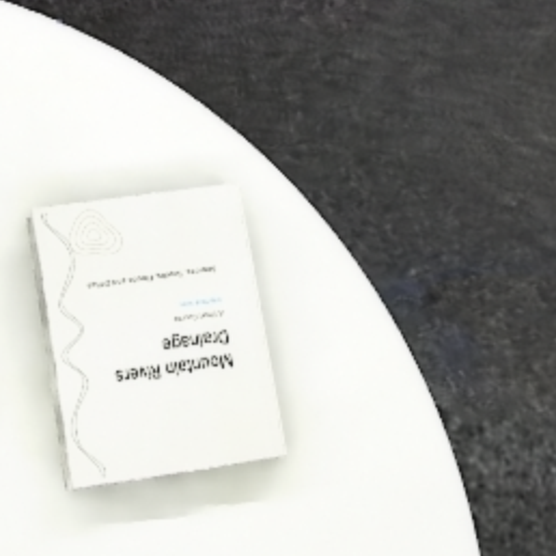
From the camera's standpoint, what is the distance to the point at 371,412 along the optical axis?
1294 millimetres

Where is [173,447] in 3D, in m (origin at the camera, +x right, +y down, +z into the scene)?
(-0.087, 0.139, 1.207)

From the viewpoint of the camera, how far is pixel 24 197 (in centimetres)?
125.0

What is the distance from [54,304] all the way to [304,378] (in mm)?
233

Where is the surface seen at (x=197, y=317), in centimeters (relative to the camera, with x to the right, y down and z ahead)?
(-6.9, 3.4, 123.0)

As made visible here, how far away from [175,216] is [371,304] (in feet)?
0.65

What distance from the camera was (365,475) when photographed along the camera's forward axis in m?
1.28

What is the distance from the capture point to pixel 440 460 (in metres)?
1.30

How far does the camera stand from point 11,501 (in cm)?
120.5

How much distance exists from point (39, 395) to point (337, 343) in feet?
0.87

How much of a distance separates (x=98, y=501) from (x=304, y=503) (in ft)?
0.58

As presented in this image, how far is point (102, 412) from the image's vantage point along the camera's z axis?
3.927ft

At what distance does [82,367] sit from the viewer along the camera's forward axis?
1199mm

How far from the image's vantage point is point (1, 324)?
4.024ft

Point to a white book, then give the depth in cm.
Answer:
[179, 397], 121.5 cm
